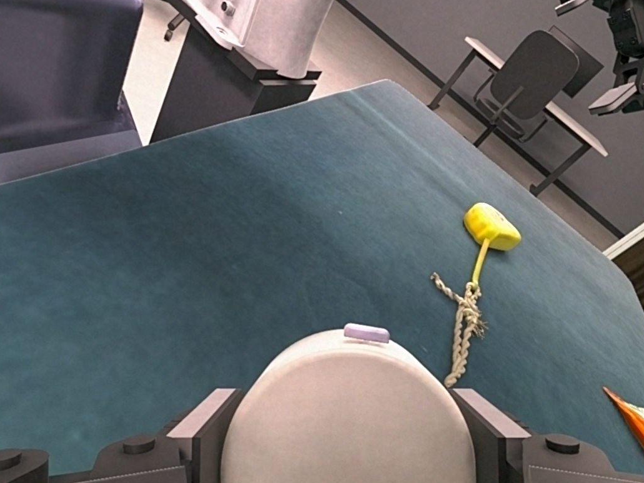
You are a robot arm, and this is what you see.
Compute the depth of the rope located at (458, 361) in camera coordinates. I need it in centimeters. About 34.9 centimetres.
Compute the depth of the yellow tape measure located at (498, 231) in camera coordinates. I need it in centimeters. About 54.9 centimetres.
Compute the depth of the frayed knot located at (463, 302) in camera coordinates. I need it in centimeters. About 42.2 centimetres.
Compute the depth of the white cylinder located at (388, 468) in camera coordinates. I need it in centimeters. About 8.4 centimetres.
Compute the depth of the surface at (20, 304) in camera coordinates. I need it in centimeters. About 20.6 centimetres.
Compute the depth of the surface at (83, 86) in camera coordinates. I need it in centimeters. About 49.2 centimetres.
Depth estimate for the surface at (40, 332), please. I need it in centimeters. About 20.1 centimetres.
